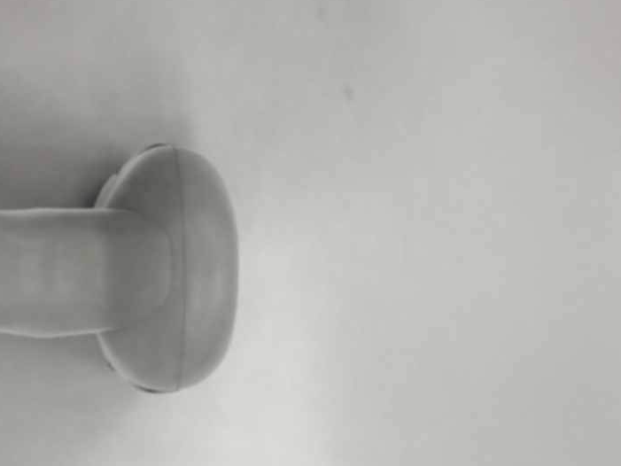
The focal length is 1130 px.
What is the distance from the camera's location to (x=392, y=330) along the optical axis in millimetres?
425

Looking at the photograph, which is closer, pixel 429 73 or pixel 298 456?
pixel 298 456

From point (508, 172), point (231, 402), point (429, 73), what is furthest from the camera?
point (508, 172)

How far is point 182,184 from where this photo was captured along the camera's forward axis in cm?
27.2

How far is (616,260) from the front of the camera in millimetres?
517

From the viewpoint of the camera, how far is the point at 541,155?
0.484 metres

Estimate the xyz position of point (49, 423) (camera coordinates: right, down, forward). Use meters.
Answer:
(-0.078, 0.056, 0.331)

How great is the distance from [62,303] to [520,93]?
26.7cm

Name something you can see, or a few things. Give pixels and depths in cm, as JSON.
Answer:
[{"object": "light grey barcode scanner", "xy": [151, 286], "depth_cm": 26.2}]

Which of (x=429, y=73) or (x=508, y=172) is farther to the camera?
(x=508, y=172)

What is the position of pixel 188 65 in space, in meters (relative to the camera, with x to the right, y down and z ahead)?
(-0.040, -0.054, 0.367)

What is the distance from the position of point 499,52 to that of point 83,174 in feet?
0.657

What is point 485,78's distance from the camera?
462mm

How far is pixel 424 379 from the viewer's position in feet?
1.429

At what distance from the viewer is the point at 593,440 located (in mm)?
504

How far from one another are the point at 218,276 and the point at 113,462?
0.108 metres

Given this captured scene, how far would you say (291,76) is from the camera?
0.396 metres

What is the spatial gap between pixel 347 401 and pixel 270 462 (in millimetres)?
40
